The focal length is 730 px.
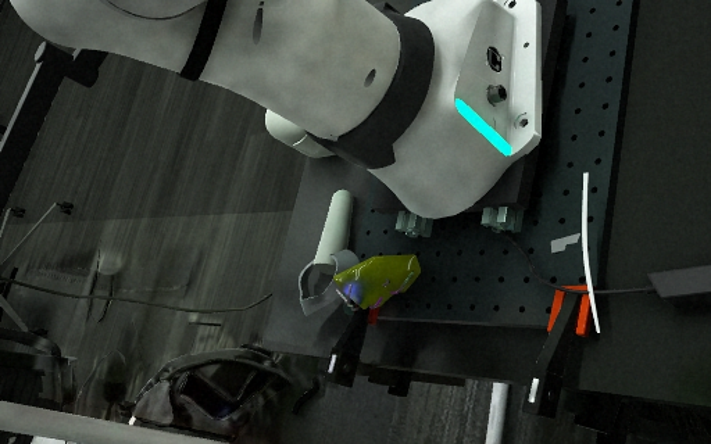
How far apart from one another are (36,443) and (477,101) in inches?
49.68

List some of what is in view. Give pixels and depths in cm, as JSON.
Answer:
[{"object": "controller", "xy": [329, 255], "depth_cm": 77.5}, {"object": "yellow-green faceted block", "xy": [386, 282], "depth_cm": 68.5}, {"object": "dark grey slab", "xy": [693, 292], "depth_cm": 49.4}, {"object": "rucksack", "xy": [220, 398], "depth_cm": 199.9}]

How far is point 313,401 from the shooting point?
1.964 meters

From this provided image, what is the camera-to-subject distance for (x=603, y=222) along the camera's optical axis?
579 mm

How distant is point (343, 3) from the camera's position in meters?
0.516

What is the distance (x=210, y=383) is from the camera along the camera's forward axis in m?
1.970

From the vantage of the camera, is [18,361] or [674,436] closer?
[674,436]

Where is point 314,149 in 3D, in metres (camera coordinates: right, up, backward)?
(-0.046, 0.082, -0.820)

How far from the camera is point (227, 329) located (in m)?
2.356

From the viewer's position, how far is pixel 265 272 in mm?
2315

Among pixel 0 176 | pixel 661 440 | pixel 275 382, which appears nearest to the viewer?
pixel 661 440

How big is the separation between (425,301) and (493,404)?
3.051ft

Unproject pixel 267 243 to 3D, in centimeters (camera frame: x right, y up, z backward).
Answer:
(-28.5, -7.0, -236.5)

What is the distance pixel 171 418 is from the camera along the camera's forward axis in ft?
6.438

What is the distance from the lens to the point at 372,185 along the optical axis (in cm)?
79.3

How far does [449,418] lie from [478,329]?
1.060 metres

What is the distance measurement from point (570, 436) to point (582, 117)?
3.198 ft

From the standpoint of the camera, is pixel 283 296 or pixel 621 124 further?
pixel 283 296
